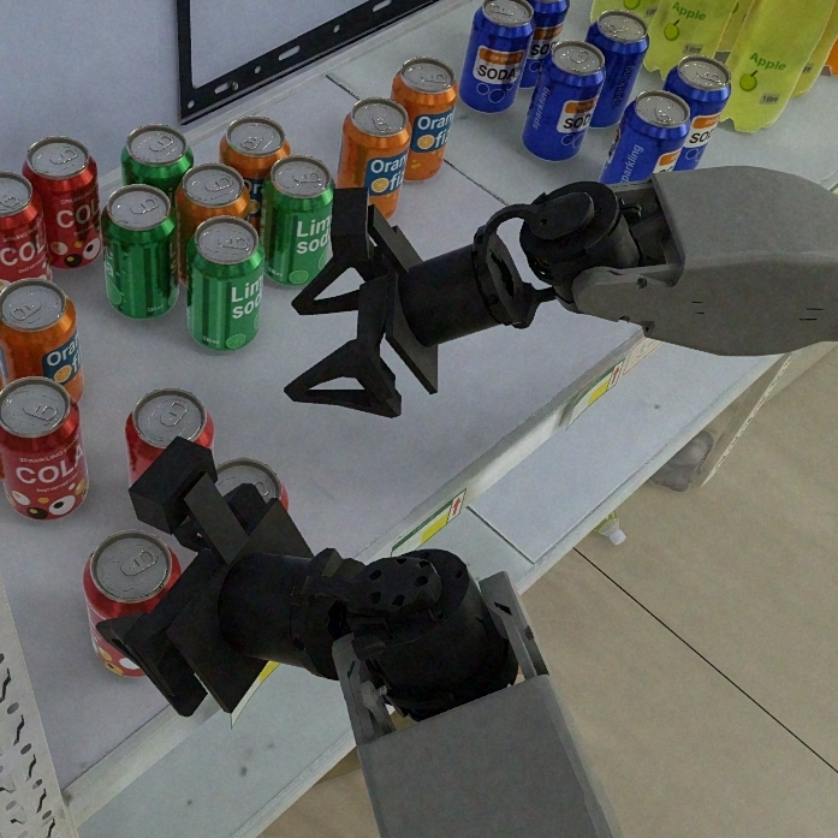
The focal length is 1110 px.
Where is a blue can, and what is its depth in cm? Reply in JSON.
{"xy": [556, 85], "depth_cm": 112.1}
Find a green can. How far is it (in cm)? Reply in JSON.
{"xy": [224, 314], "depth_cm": 95.5}
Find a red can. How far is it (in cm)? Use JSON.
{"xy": [35, 464], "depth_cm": 81.3}
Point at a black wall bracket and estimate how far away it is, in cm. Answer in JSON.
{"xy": [315, 41], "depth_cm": 127.9}
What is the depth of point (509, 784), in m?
0.458
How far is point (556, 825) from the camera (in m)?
0.445
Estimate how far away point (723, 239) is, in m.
0.666
